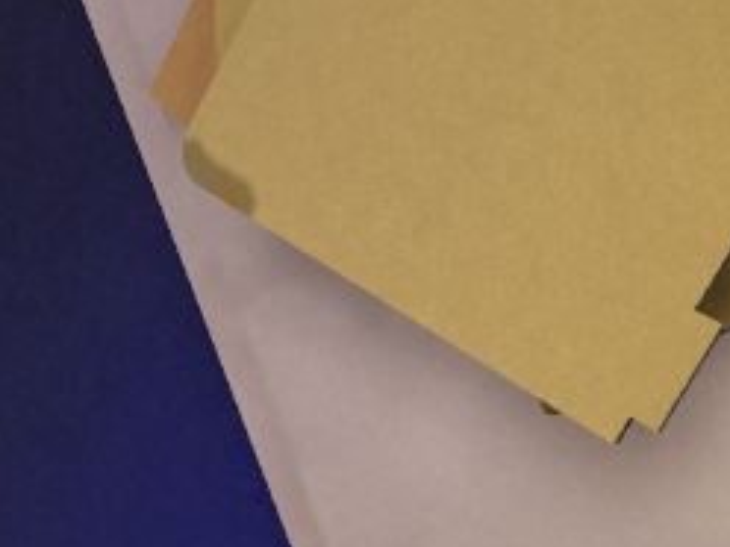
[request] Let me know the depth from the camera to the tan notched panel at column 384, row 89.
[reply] 10.0 centimeters
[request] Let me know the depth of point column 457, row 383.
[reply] 10.7 centimeters
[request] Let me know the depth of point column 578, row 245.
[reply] 8.5 centimeters
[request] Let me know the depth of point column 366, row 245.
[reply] 9.8 centimeters
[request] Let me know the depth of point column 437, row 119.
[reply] 9.6 centimeters
